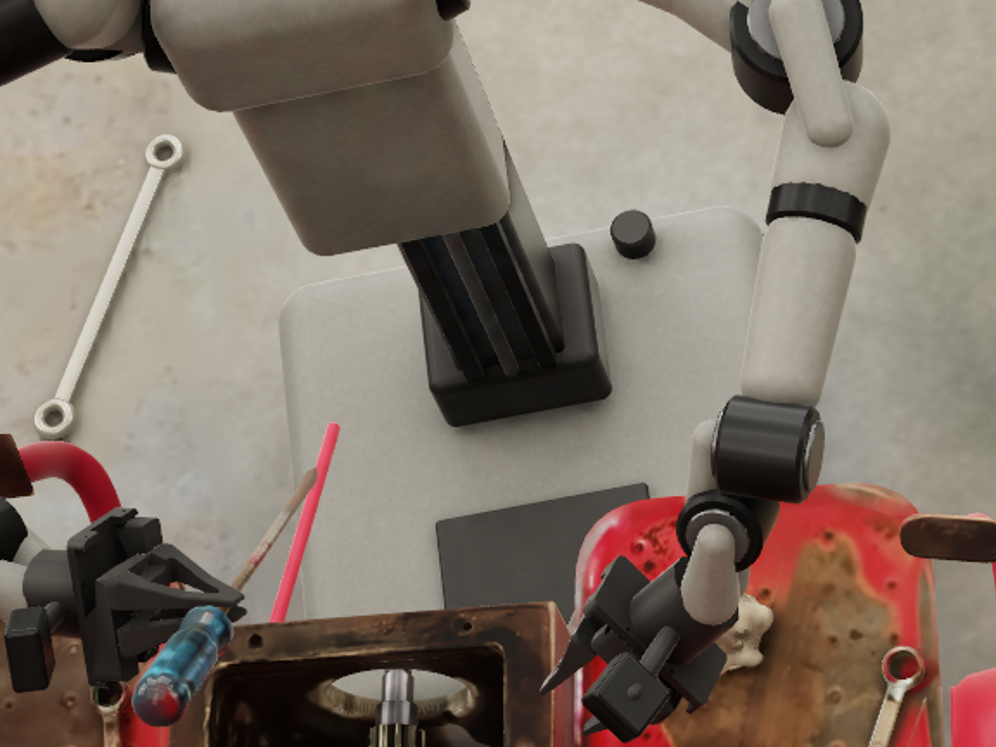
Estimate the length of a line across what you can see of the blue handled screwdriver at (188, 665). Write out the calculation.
Real size ≈ 3.3 cm
Endpoints: (162, 648), (207, 678)
Size in the image = sqrt((207 - 162)^2 + (678 - 648)^2) = 54 px
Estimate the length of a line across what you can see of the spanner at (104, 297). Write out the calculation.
Real size ≈ 35.3 cm
Endpoints: (46, 437), (172, 135)
Size in the image = sqrt((172 - 46)^2 + (437 - 135)^2) = 327 px
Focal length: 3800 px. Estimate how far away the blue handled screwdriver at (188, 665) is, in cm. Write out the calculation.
Depth = focal length * real size / size in the image = 3800 * 3.3 / 54 = 232.2 cm
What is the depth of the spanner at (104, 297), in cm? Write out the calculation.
Depth = focal length * real size / size in the image = 3800 * 35.3 / 327 = 410.2 cm
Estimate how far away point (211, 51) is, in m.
2.64
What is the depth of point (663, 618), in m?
2.48
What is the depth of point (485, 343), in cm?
342.6
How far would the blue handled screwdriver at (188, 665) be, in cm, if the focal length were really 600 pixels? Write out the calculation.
Depth = focal length * real size / size in the image = 600 * 3.3 / 54 = 36.7 cm
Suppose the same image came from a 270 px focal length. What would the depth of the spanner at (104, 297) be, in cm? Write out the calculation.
Depth = focal length * real size / size in the image = 270 * 35.3 / 327 = 29.1 cm
